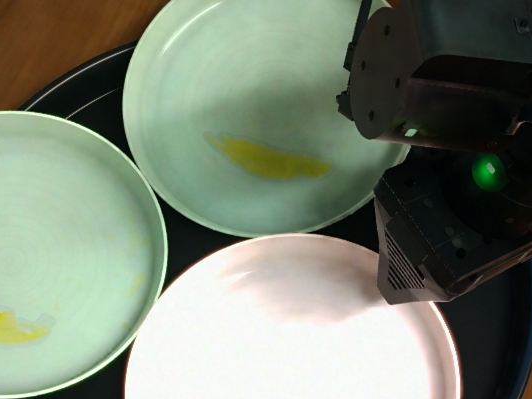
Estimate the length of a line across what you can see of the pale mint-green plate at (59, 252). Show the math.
True span ≈ 17.8 cm
Edge pixels: (26, 112), (26, 397)
Span in pixels = 397 − 112 = 285 px
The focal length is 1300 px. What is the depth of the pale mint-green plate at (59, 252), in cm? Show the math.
Depth = focal length × true span ÷ span in pixels = 1300 × 17.8 ÷ 285 = 81.2 cm
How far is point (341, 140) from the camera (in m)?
0.800
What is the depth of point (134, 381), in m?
0.731
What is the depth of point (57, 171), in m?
0.804
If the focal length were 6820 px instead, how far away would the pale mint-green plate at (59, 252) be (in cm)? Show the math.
Depth = focal length × true span ÷ span in pixels = 6820 × 17.8 ÷ 285 = 426.0 cm
